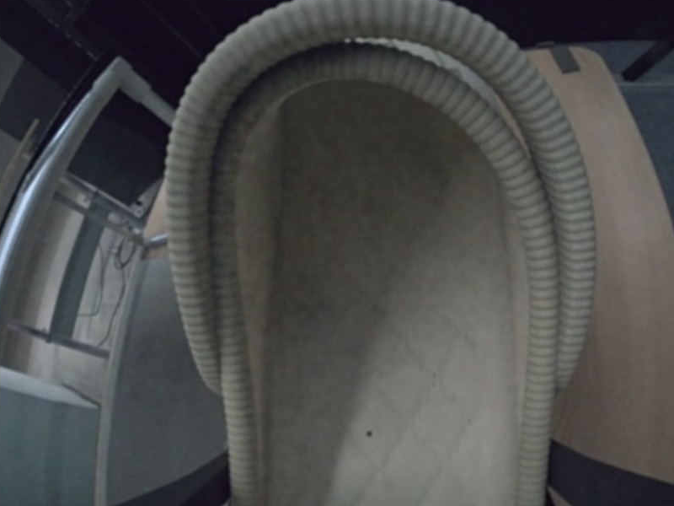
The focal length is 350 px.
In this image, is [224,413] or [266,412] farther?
[224,413]

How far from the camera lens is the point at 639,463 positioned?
4.39 inches

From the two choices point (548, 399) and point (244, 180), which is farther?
point (244, 180)

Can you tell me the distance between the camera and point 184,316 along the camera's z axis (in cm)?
6.6

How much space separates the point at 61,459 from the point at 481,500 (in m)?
1.935

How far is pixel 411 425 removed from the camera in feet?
0.288

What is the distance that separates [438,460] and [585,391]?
0.423 feet

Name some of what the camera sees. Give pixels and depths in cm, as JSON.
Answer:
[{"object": "beige clog", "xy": [318, 148], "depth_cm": 14.7}]

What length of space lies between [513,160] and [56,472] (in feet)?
6.546

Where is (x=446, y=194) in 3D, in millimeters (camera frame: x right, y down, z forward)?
(42, -23, 128)

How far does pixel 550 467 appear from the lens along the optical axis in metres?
0.061

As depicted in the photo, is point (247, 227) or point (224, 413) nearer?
point (247, 227)

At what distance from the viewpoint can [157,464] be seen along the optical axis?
10.82 inches

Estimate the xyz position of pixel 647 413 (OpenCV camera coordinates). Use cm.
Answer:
(16.8, 8.8, 12.1)

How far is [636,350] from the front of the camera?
139mm

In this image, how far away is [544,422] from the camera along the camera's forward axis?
0.199 ft

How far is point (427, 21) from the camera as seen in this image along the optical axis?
0.134ft

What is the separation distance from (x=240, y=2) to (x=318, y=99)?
123.0 cm
